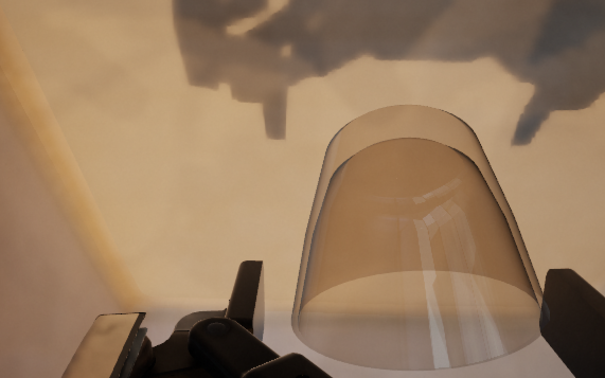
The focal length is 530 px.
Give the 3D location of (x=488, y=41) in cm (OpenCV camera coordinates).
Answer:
(5.9, -4.7, 16.9)

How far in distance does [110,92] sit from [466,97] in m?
0.13

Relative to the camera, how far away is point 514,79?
0.592 feet

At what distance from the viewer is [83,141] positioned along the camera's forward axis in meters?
0.21

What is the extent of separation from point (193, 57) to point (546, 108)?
12.5 cm

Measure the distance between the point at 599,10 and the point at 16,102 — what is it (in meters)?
0.19

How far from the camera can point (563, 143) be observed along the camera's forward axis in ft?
0.67

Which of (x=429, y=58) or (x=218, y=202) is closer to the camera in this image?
(x=429, y=58)

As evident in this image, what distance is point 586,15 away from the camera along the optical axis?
160 millimetres

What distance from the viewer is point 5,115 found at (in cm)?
18.2

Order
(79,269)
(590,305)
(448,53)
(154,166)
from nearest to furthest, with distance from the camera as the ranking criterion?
(590,305) → (448,53) → (154,166) → (79,269)

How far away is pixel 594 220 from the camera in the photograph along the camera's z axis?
0.24 m

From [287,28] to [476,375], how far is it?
0.23 meters

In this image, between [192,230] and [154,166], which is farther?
[192,230]

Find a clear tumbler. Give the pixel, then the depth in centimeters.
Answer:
(370, 257), 14.0 centimeters

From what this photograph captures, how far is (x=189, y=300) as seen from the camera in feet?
1.03

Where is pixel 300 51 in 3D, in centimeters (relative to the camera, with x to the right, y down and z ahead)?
(-0.1, -4.5, 17.4)

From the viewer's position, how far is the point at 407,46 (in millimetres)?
171
